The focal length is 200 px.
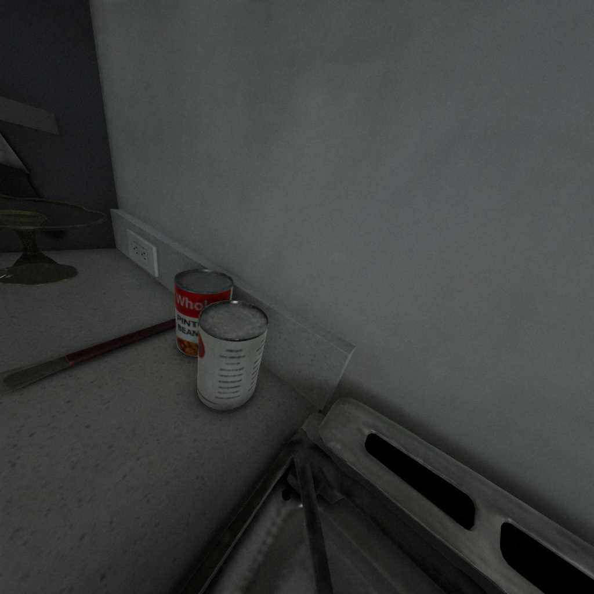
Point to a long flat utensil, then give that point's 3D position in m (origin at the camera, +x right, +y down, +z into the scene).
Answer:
(12,383), at (-0.292, 0.088, 0.208)

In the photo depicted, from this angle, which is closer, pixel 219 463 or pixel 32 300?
pixel 219 463

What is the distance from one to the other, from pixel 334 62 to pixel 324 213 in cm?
12.7

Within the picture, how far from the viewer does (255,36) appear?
220mm

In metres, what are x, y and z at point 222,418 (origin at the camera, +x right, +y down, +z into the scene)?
(-0.086, 0.140, 0.234)

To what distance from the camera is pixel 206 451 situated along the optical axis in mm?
203

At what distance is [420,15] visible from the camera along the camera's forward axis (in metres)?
0.147

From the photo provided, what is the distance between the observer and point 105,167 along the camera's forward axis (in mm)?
482

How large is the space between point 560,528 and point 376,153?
32.6 cm

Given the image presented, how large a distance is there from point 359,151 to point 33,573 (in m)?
0.387

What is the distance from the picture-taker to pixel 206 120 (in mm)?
289

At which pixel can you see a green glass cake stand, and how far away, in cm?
(34, 213), 34.8 cm

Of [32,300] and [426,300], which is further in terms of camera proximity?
[32,300]

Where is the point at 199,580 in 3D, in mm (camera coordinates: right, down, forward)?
(-54, 158, 113)

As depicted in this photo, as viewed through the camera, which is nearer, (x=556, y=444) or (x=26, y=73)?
(x=556, y=444)

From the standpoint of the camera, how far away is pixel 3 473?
0.160 metres

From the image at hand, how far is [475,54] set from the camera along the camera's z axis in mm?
137

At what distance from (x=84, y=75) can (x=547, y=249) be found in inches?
30.35

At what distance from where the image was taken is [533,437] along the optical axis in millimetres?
169
